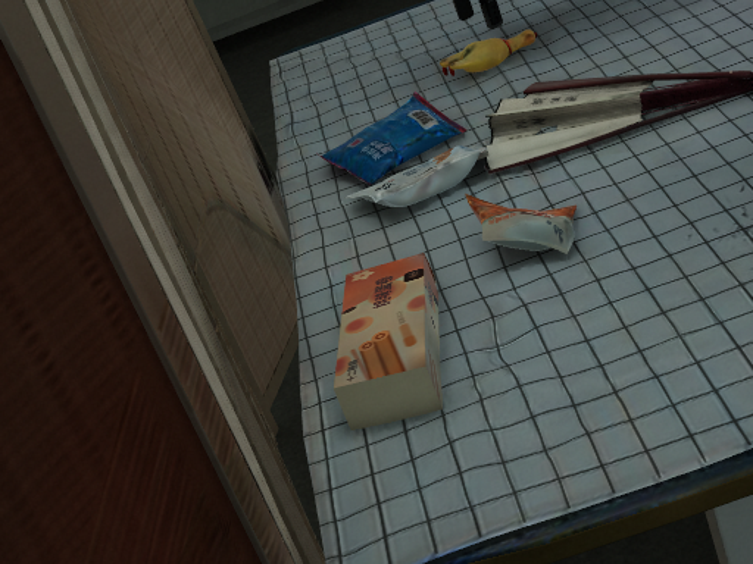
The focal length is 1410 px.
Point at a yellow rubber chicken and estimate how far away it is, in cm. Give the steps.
Position in the image: (483, 53)
Endpoints: (441, 65), (532, 44)
Size in the image = sqrt((532 - 441)^2 + (65 - 44)^2) = 93 px
Actual size ≈ 13.8 cm
Depth = focal length * actual size / size in the image = 1410 * 13.8 / 93 = 209.2 cm
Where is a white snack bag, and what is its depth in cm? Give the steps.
Position in the image: (439, 172)
Endpoints: (375, 202), (488, 151)
Size in the image = sqrt((488 - 375)^2 + (202 - 151)^2) = 124 px
Actual size ≈ 14.6 cm
Depth = focal length * actual size / size in the image = 1410 * 14.6 / 124 = 166.0 cm
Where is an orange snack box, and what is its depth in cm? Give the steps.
Position in the image: (402, 290)
Endpoints: (338, 343), (439, 339)
Size in the image = sqrt((439 - 338)^2 + (343 - 339)^2) = 101 px
Actual size ≈ 9.9 cm
Depth = focal length * actual size / size in the image = 1410 * 9.9 / 101 = 138.2 cm
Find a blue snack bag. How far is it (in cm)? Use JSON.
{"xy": [400, 132], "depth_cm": 178.9}
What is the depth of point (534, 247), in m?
1.459
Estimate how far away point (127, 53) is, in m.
2.492
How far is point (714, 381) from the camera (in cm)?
119.1
